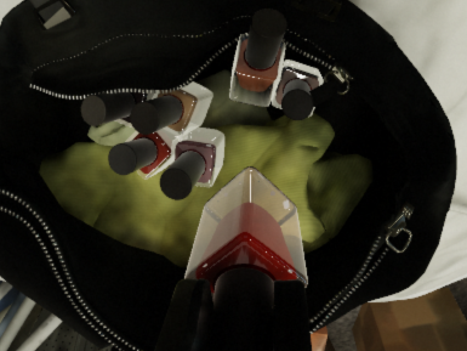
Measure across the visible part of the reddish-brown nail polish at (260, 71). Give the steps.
Actual size ≈ 2.7 cm
Edge pixels: (232, 66), (281, 75)
Size in pixels = √((281 − 232)² + (75 − 66)²) = 50 px
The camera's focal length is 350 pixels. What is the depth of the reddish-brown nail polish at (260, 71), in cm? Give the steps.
Distance from the camera = focal length × actual size / size in pixels = 350 × 2.7 / 50 = 18.9 cm
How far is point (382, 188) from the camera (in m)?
0.276
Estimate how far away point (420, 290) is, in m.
0.370
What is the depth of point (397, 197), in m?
0.163
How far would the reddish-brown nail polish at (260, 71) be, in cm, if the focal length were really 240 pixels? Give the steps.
Distance from the camera = focal length × actual size / size in pixels = 240 × 2.7 / 50 = 13.0 cm
